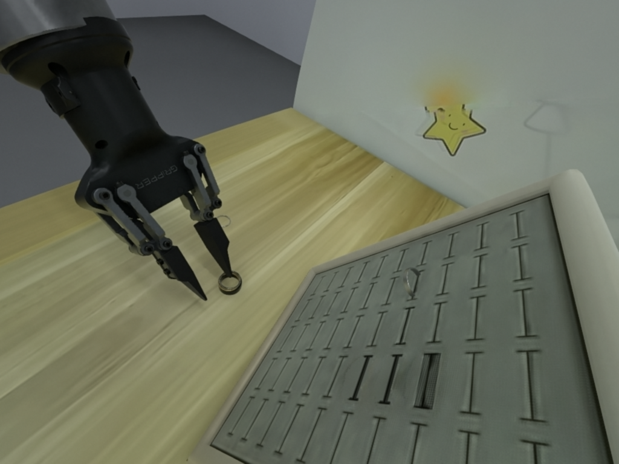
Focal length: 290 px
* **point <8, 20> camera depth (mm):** 139
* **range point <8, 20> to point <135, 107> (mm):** 61
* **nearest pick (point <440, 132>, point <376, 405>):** point <376, 405>
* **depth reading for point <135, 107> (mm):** 185
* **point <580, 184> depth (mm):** 148
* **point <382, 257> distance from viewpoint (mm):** 234
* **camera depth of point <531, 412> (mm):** 90
